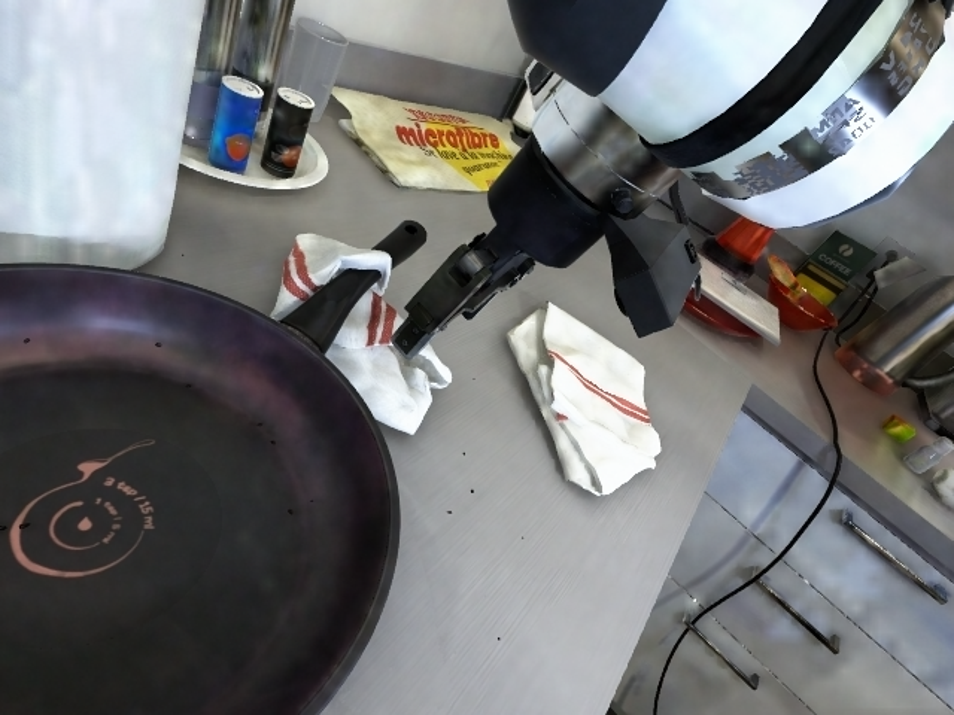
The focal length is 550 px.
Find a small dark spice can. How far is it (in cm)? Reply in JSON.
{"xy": [294, 119], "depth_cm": 60.5}
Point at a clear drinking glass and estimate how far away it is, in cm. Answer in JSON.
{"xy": [319, 72], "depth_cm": 75.1}
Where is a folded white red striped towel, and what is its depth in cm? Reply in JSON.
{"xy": [576, 365], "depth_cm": 61.3}
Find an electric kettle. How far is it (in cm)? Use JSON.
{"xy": [911, 331], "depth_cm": 105.0}
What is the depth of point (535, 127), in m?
0.309
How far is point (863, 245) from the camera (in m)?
1.208
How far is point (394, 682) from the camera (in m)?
0.312
